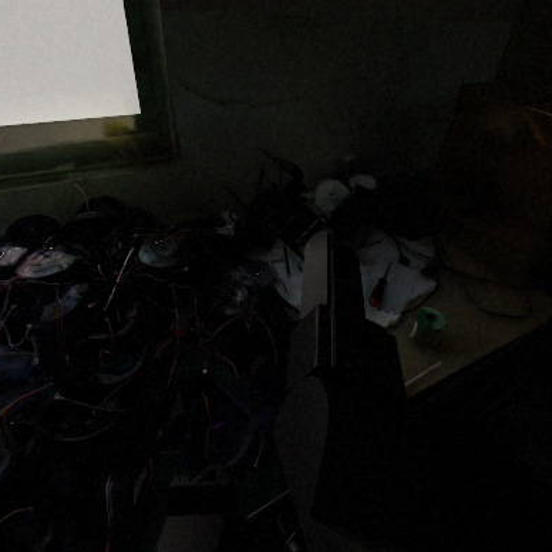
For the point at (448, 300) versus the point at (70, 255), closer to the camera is the point at (70, 255).
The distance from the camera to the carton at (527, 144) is 732 millimeters.
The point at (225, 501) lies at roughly 422 millimeters from the camera.
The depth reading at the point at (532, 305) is 832 millimeters.
